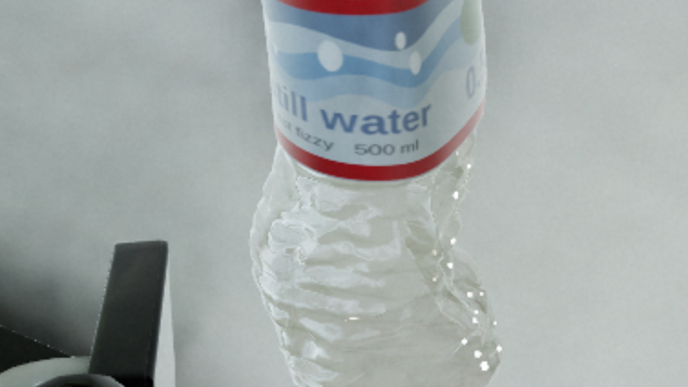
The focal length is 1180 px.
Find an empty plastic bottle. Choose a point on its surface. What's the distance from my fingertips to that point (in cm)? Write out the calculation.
Where the fingertips would meet: at (425, 274), depth ≈ 16.9 cm
Empty plastic bottle: at (347, 245), depth ≈ 22.7 cm
Ahead = object depth − fingertip depth = 22.7 − 16.9 = 5.8 cm
Right of the fingertips ≈ -0.8 cm
Down from the fingertips ≈ 0.5 cm
Straight-line distance = √(ahead² + right² + down²) = √(5.8² + (-0.8)² + 0.5²) = 5.9 cm
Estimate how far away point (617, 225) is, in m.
0.30
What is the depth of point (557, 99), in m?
0.28
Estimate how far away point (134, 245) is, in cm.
15.2
